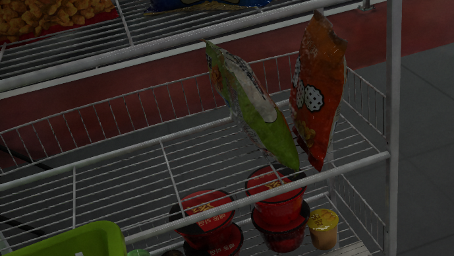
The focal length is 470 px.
What length does the yellow-lidded cup at pixel x=321, y=224 have? Answer in a sentence.
Answer: Along its longest axis, the yellow-lidded cup at pixel x=321, y=224 measures 8.4 cm.
Depth reading at the white wire rack at pixel x=393, y=57? Answer in a sentence.
Answer: Relative to the camera, the white wire rack at pixel x=393, y=57 sits at a depth of 65.4 cm.
Any idea how wide the yellow-lidded cup at pixel x=321, y=224 is? Answer in a sentence.
Answer: To fit around the yellow-lidded cup at pixel x=321, y=224, the fingers should spread 5.8 cm.
Compute the depth of the orange snack bag at pixel x=319, y=88 in camera coordinates. Answer in a sentence.
Answer: The depth of the orange snack bag at pixel x=319, y=88 is 69.4 cm.
